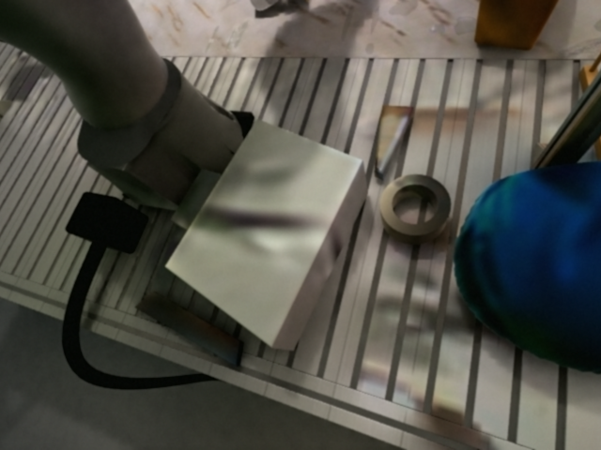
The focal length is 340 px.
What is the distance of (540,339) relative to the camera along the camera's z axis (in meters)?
0.344

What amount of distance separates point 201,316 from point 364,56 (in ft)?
1.781

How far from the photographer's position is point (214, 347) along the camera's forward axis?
0.489 meters

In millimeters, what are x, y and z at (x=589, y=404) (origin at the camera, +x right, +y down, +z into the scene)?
(317, 198, 380)

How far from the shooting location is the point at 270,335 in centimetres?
39.1

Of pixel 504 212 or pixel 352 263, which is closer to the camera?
pixel 504 212

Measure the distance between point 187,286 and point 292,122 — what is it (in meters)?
0.342

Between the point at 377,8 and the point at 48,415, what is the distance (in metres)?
1.781

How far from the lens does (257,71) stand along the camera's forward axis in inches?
27.58

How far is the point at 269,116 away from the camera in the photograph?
644 millimetres

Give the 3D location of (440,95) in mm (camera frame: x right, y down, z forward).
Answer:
(232, -215, 570)

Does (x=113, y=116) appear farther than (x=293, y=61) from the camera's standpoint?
No

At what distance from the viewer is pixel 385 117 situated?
0.548m

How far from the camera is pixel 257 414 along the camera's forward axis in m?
1.157

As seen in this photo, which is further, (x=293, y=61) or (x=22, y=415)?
(x=22, y=415)

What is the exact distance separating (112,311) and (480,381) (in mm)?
558

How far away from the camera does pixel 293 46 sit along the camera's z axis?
2.279ft

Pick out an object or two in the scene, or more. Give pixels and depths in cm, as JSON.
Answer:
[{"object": "dark flat bar", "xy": [208, 337], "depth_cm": 49.6}, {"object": "tape roll", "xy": [414, 187], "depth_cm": 48.8}]
